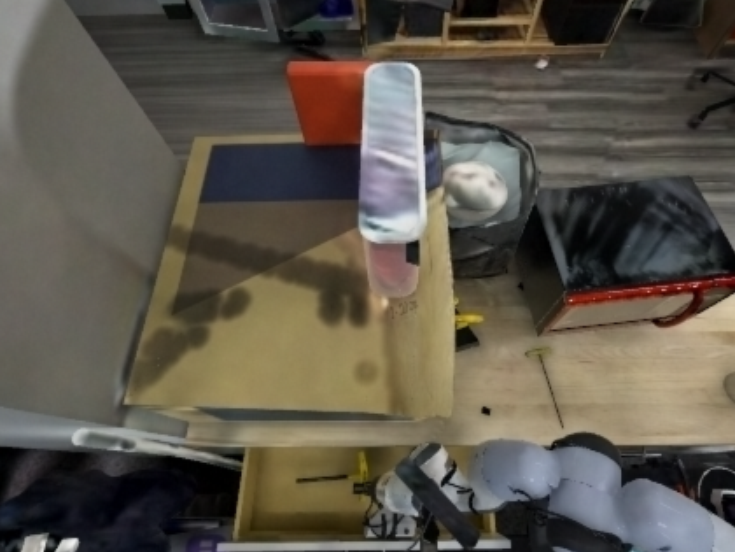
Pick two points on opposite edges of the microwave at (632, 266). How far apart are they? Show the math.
Physical span ≈ 41.9 cm
Edge pixels: (624, 182), (638, 325)
Span in pixels = √((638 − 624)² + (325 − 182)²) = 144 px
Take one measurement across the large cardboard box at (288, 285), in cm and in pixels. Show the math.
Physical span ≈ 77.1 cm
Edge pixels: (288, 134), (288, 421)
Span in pixels = 421 − 134 = 287 px
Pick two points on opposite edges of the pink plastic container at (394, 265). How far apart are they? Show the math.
Physical span ≈ 11.0 cm
Edge pixels: (365, 266), (420, 266)
Span in pixels = 420 − 365 = 55 px
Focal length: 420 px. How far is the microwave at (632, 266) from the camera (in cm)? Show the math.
Depth = focal length × physical span ÷ span in pixels = 420 × 41.9 ÷ 144 = 122.2 cm
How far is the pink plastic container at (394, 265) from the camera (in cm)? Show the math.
Depth = focal length × physical span ÷ span in pixels = 420 × 11.0 ÷ 55 = 84.0 cm
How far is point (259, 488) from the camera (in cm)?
124.2
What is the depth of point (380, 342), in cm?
92.3
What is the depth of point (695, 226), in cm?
112.2
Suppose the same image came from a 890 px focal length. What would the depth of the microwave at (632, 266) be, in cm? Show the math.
Depth = focal length × physical span ÷ span in pixels = 890 × 41.9 ÷ 144 = 259.0 cm
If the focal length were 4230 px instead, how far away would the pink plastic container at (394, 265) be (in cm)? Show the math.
Depth = focal length × physical span ÷ span in pixels = 4230 × 11.0 ÷ 55 = 846.0 cm
